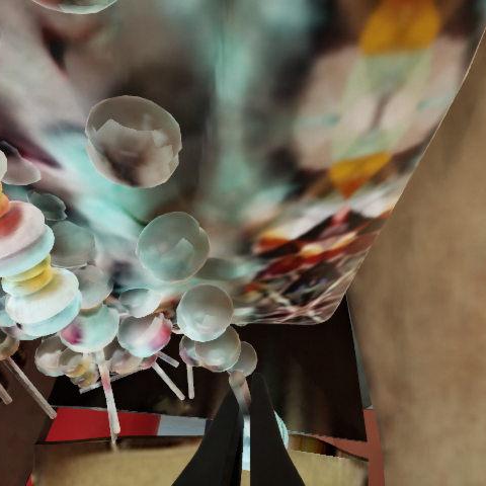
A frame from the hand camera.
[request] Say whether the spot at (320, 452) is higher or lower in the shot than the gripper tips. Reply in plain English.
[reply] The spot at (320, 452) is lower in the shot.
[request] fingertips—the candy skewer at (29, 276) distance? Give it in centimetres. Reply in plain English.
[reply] The candy skewer at (29, 276) sits 9.0 cm from the gripper's fingertips.
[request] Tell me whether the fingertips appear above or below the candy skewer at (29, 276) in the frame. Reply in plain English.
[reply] In the frame, the fingertips are below the candy skewer at (29, 276).
